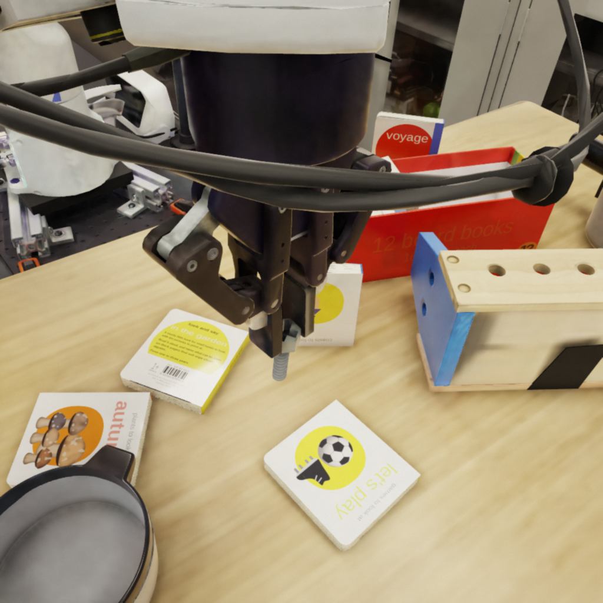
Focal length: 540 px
How far is the flat white book at (x=181, y=341) located from point (x=272, y=311)?
Answer: The estimated distance from point (x=272, y=311) to the flat white book at (x=181, y=341) is 29.6 centimetres.
I'm trying to tell which is farther from the camera, point (x=272, y=311) or the flat white book at (x=181, y=341).
Answer: Of point (x=272, y=311) and the flat white book at (x=181, y=341), the one sitting further away is the flat white book at (x=181, y=341).
Let me know the depth of point (x=53, y=291).
Answer: Along the camera's viewing axis, point (x=53, y=291) is 60.9 centimetres out.
Looking at this photo, what's the depth of point (x=582, y=569)?
Answer: Seen from the camera, point (x=582, y=569) lies at a depth of 41.2 centimetres.
Could you estimate how far point (x=401, y=507) is from the camera?
Answer: Point (x=401, y=507) has a depth from the camera of 44.3 centimetres.
What's the length of the vector from point (x=337, y=543) to point (x=53, y=291)?
Answer: The vector from point (x=337, y=543) to point (x=53, y=291) has a length of 41.1 centimetres.
